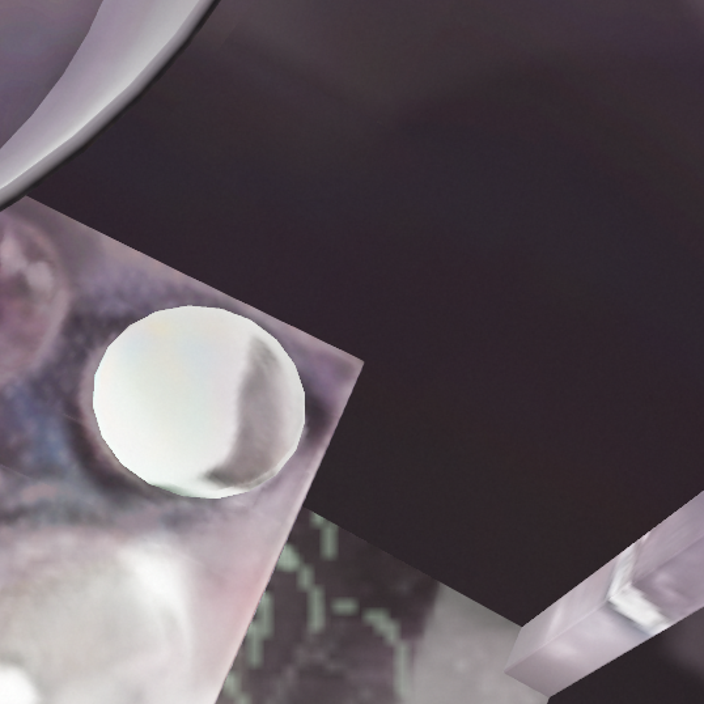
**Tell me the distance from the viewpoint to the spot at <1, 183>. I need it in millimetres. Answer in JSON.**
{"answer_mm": 460}

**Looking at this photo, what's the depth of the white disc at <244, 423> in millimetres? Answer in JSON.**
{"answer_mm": 646}

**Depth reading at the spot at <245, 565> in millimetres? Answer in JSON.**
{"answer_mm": 623}

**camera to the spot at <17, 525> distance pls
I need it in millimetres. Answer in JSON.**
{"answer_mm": 607}

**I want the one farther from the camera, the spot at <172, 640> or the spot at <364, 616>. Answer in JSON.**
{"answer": "spot at <364, 616>"}

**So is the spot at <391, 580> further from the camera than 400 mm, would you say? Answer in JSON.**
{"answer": true}

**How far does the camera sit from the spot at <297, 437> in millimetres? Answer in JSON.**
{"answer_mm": 659}

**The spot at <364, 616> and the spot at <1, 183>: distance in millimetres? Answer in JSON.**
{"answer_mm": 452}

